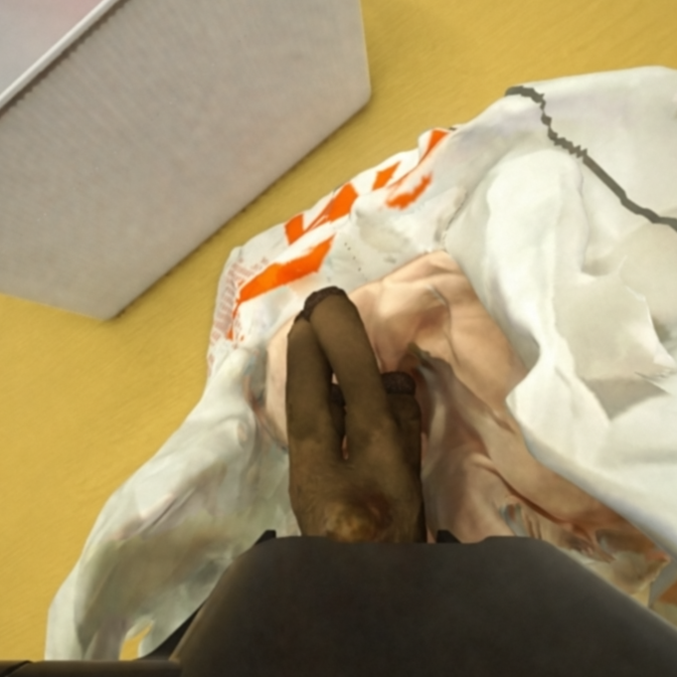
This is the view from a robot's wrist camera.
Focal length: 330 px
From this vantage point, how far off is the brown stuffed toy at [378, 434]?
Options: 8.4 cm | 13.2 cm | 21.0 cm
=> 13.2 cm
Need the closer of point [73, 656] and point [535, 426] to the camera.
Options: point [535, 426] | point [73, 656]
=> point [535, 426]
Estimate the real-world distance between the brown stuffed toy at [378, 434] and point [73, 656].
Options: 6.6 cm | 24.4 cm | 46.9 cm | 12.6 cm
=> 12.6 cm
